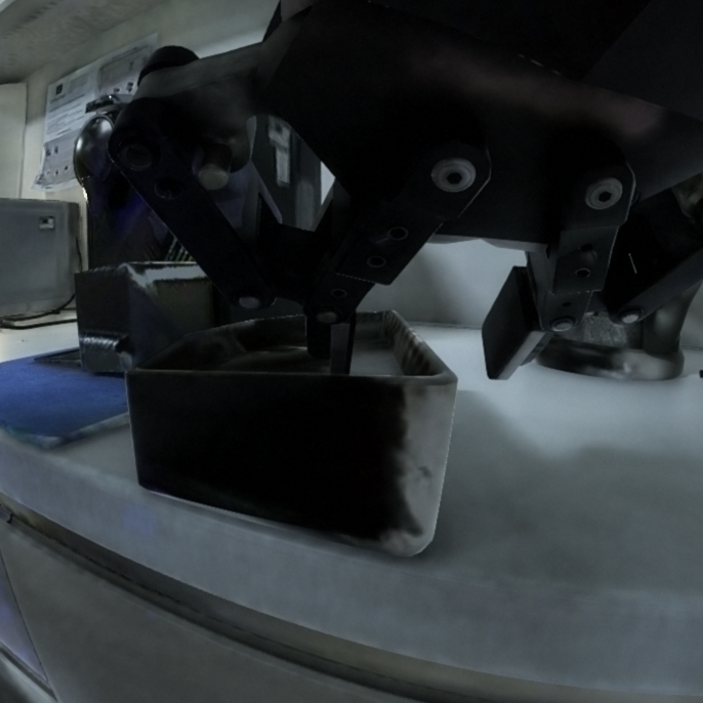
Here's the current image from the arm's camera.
(1) how much to move the arm left or right and up or down so it lines up with the spot at 60,659
I need it in cm. Use signs: + is right and down.
Solution: [-20.6, 14.5]
(2) How far forward is the spot at 60,659, measured from the fingertips along where the gripper points? I need it in cm.
Solution: 16.0
